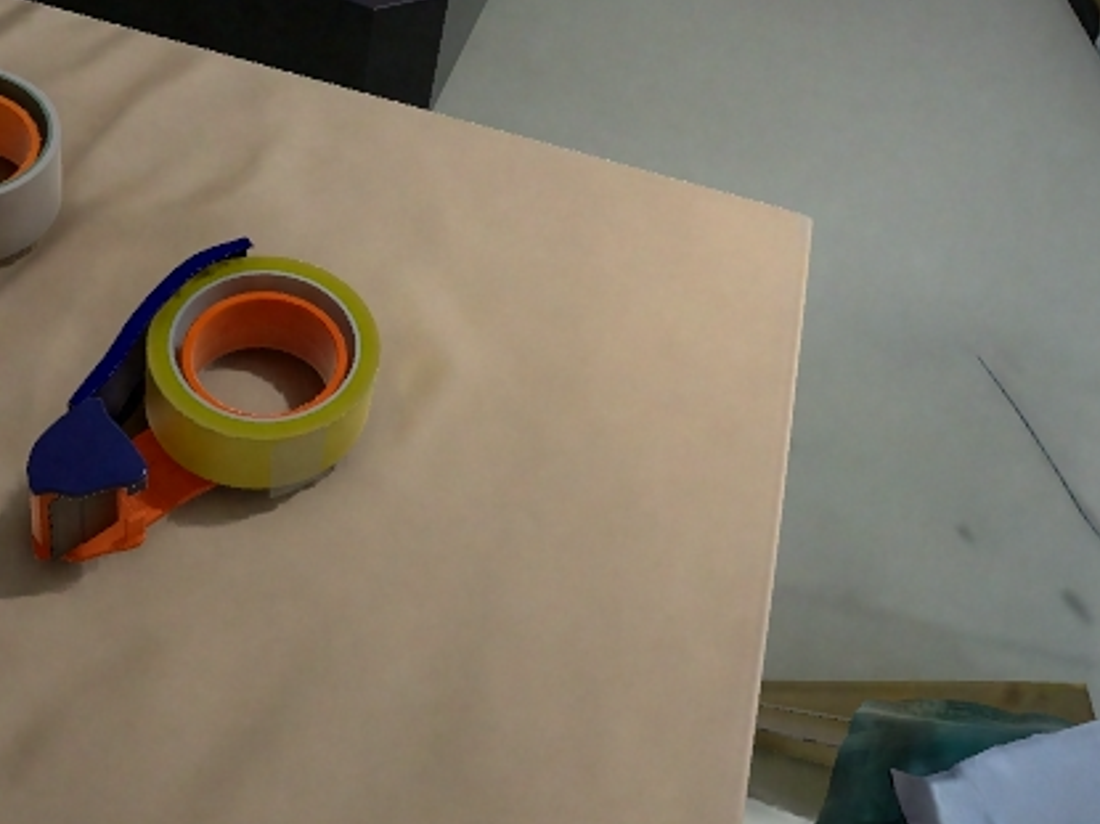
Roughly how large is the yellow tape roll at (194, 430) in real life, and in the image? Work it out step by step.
Actual size ≈ 9.5 cm
Opposite edges: (145, 372), (376, 372)
Size in the image = 376 - 145 = 231 px
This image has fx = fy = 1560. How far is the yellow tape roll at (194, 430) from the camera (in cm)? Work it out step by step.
Distance = focal length × actual size / size in the image = 1560 × 9.5 / 231 = 64.2 cm
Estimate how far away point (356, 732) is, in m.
0.631
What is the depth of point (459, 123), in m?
0.866
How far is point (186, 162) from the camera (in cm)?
79.5
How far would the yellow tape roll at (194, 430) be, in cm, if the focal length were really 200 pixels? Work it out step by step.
Distance = focal length × actual size / size in the image = 200 × 9.5 / 231 = 8.2 cm
